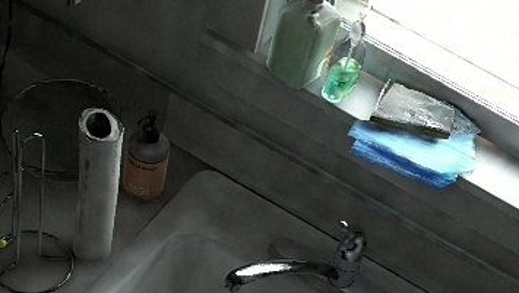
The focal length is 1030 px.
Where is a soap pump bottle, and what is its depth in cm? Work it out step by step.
Location: (317, 24)
Opposite edges: (273, 32), (331, 51)
Span in the image = √((331 - 273)² + (51 - 32)²) = 61 px
Real span ≈ 9.5 cm
Depth = focal length × real span / span in the image = 1030 × 9.5 / 61 = 160.4 cm
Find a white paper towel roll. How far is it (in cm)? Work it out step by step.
Location: (95, 245)
Opposite edges: (79, 185), (118, 187)
Span in the image = √((118 - 79)² + (187 - 185)²) = 39 px
Real span ≈ 5.4 cm
Depth = focal length × real span / span in the image = 1030 × 5.4 / 39 = 142.6 cm
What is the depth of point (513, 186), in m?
1.614
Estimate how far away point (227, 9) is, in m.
1.598
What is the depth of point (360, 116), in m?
1.613
